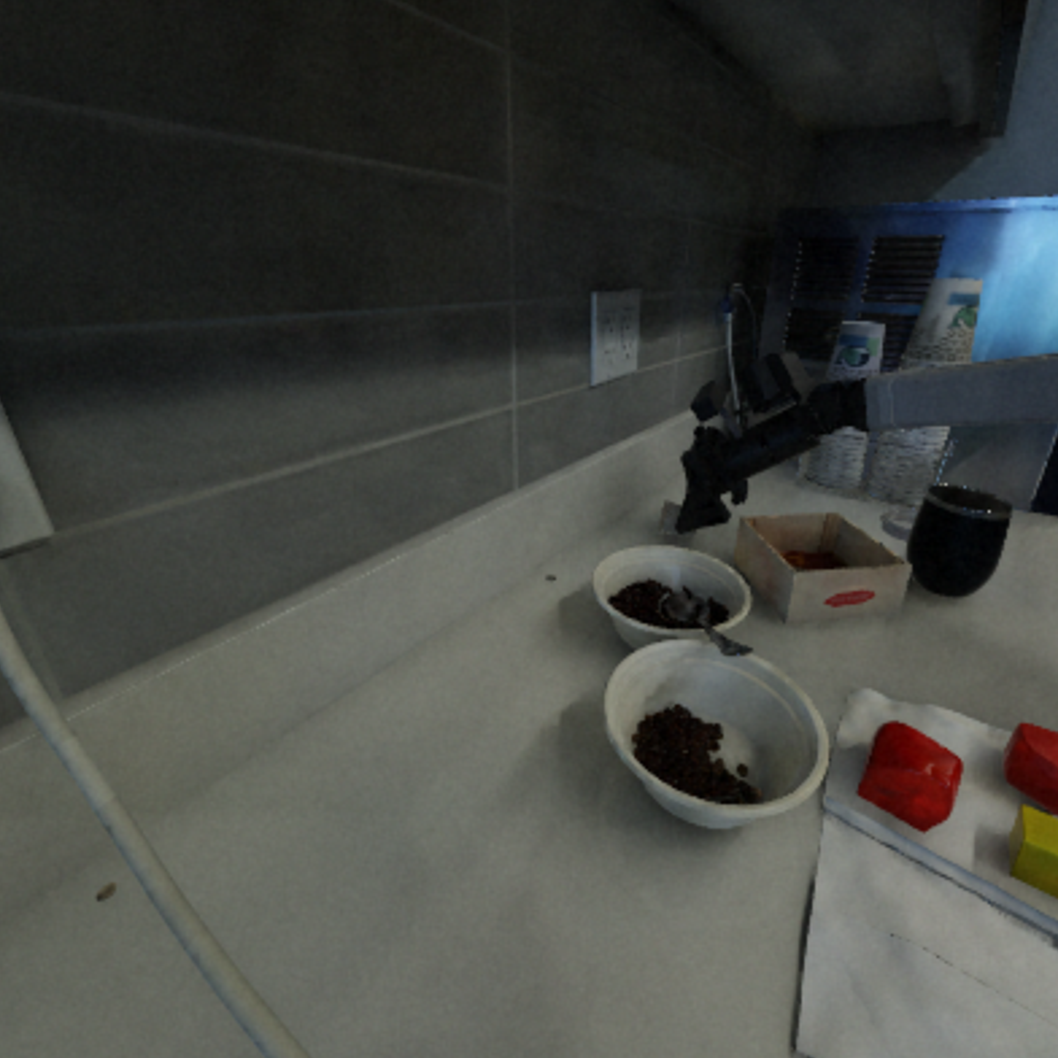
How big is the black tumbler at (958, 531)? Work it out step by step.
Physical span ≈ 13.1 cm
Opposite edges: (938, 593), (973, 488)
Span in the image = √((973 − 938)² + (593 − 488)²) = 111 px
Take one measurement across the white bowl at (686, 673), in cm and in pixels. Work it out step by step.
Physical span ≈ 15.0 cm
Opposite edges: (634, 650), (790, 806)
Span in the image = √((790 − 634)² + (806 − 650)²) = 221 px
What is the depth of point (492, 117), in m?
0.46
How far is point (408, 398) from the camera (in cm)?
45.7
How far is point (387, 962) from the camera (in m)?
0.28
